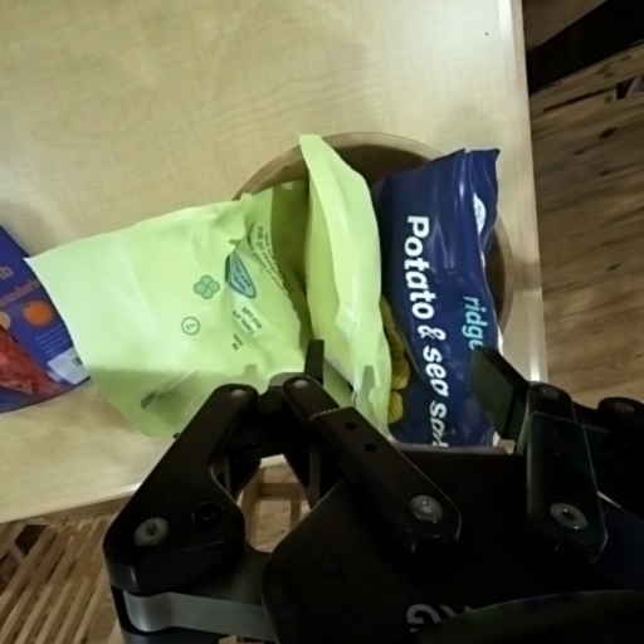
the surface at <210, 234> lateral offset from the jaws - left 11.5 cm
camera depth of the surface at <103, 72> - 38.7 cm
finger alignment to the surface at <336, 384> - left 2.3 cm, down 10.3 cm
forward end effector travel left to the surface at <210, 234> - 11.7 cm
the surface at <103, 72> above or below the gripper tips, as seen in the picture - above
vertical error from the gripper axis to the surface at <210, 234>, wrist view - up 3.9 cm
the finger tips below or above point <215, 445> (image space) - above
